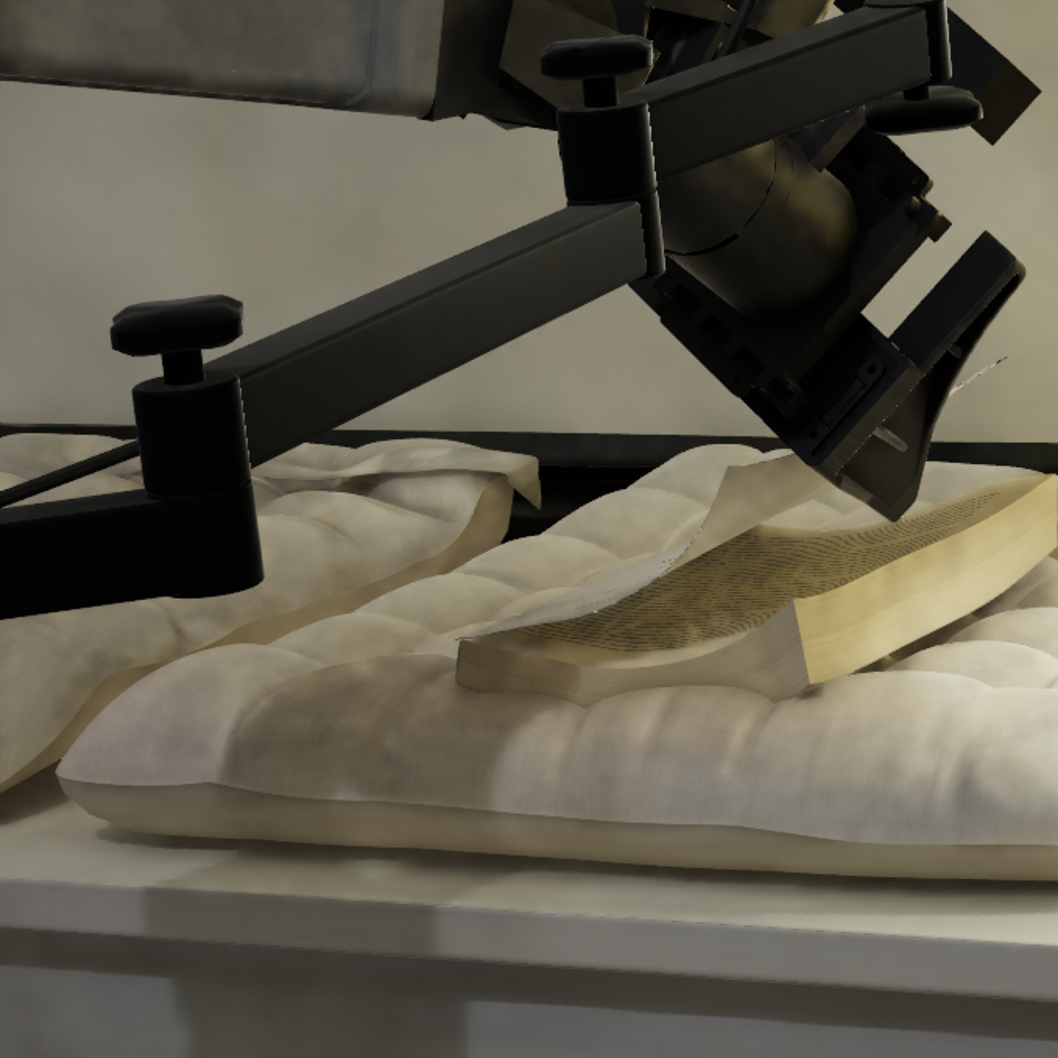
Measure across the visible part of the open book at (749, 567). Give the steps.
Actual span ≈ 7.4 cm
Endpoints: (715, 498), (810, 690)
Apparent span = √((810 − 715)² + (690 − 498)²) = 214 px
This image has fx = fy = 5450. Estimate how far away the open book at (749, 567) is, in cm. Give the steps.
Distance = focal length × actual span / apparent span = 5450 × 7.4 / 214 = 188.5 cm
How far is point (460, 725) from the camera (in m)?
1.919
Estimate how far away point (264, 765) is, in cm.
195.3
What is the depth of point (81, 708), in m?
2.093
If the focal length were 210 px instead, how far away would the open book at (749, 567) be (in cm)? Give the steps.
Distance = focal length × actual span / apparent span = 210 × 7.4 / 214 = 7.3 cm
